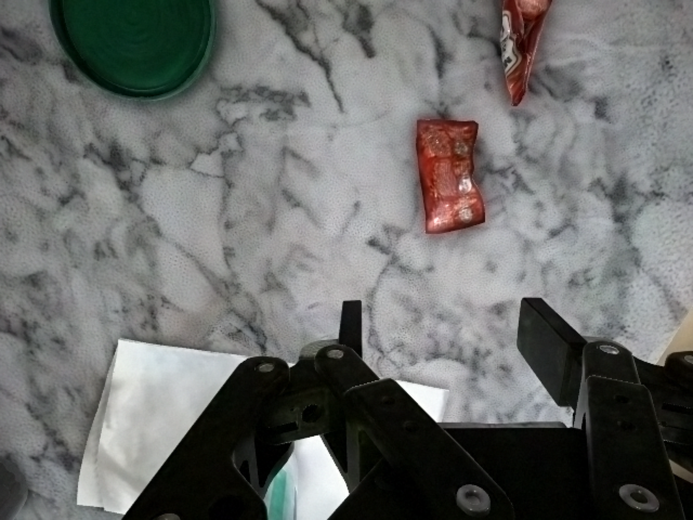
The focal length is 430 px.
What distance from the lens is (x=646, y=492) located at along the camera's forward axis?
0.223ft

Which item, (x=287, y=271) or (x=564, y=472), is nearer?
(x=564, y=472)

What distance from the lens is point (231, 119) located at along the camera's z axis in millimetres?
250

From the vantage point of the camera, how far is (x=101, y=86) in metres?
0.24

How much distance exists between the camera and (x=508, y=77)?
0.23 m

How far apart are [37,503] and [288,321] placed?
0.25 meters

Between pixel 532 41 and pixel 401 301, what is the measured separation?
0.16 meters

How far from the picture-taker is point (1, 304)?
284mm

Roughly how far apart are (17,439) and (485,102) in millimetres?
391

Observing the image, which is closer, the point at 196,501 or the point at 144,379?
the point at 196,501

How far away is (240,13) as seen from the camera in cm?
23.5

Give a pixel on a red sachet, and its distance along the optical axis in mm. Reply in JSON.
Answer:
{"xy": [454, 205], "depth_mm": 253}

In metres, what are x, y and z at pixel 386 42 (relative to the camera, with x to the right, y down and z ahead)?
(0.022, -0.120, 0.239)

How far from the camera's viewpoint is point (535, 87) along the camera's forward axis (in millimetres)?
245

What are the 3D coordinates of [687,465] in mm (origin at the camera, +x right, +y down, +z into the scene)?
(86, 52, 110)

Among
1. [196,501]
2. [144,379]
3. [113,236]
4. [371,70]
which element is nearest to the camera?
[196,501]

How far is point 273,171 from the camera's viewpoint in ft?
0.85

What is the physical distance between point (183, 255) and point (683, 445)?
255mm
